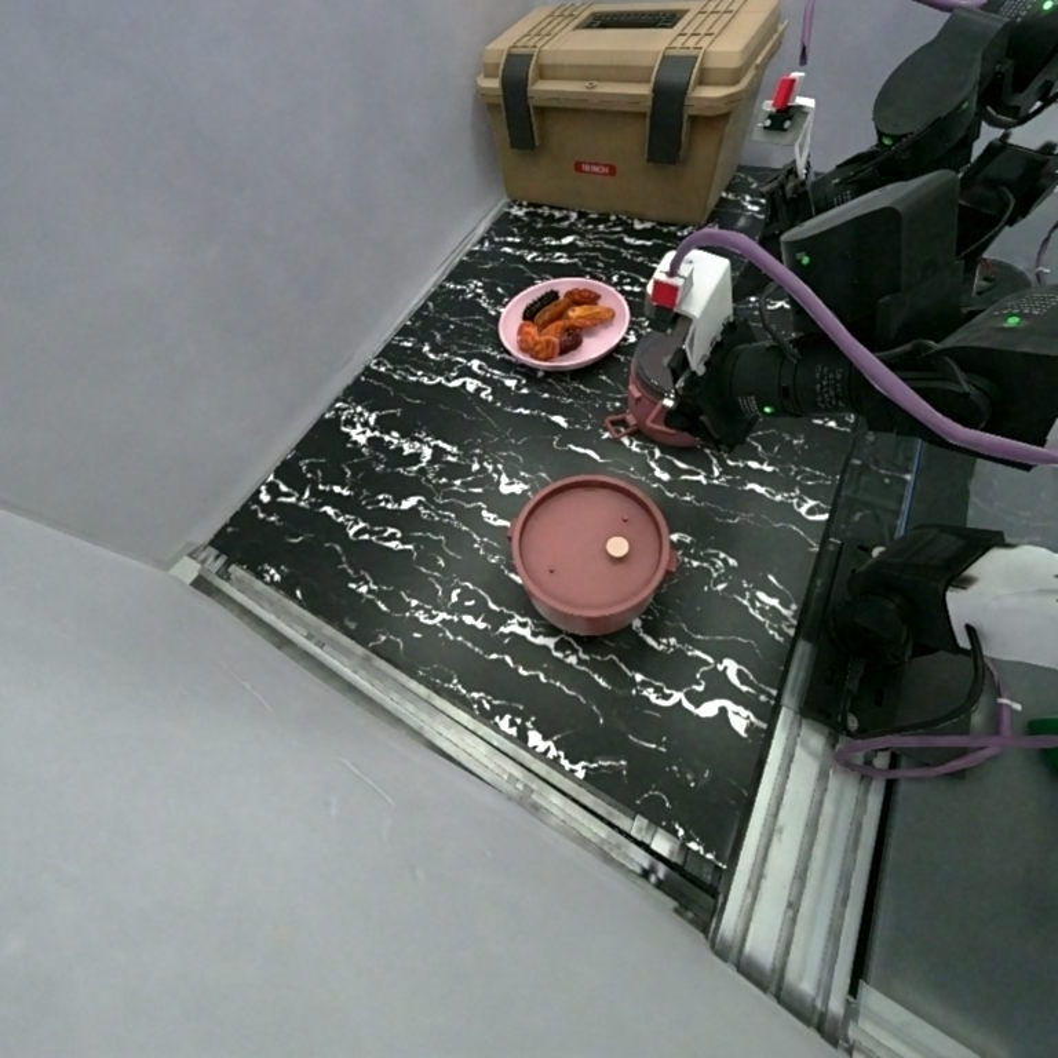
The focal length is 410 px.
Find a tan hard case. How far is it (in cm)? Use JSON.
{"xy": [628, 90], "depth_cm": 61.2}
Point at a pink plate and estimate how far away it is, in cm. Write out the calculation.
Position in the image: (595, 335)
Endpoints: (498, 324), (627, 324)
Size in pixels = 627 - 498 = 129 px
Physical size ≈ 19.8 cm
Depth = focal length * physical size / size in pixels = 410 * 19.8 / 129 = 62.9 cm
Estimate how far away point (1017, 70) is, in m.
0.321
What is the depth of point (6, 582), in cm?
28.6
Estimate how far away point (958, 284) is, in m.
0.223
